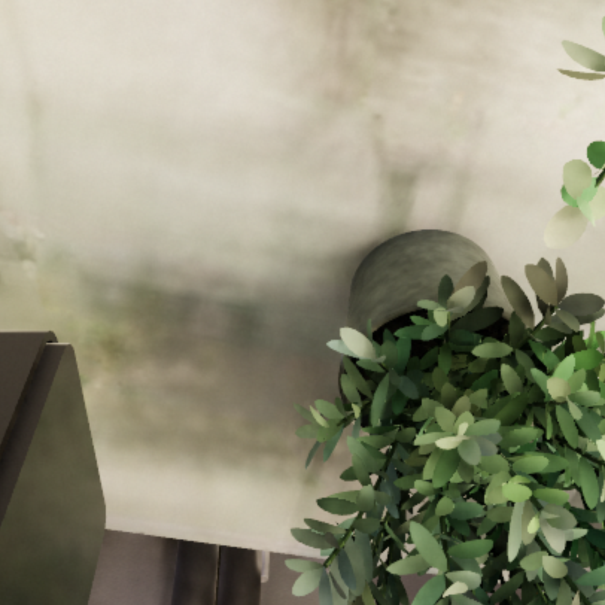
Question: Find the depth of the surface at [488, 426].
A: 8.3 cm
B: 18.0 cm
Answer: B

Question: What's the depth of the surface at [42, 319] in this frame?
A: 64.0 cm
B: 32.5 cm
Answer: B

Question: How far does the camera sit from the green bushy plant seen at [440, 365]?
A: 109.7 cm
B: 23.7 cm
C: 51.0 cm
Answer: B

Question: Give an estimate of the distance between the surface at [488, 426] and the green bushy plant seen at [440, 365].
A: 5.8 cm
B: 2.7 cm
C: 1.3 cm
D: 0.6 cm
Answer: A

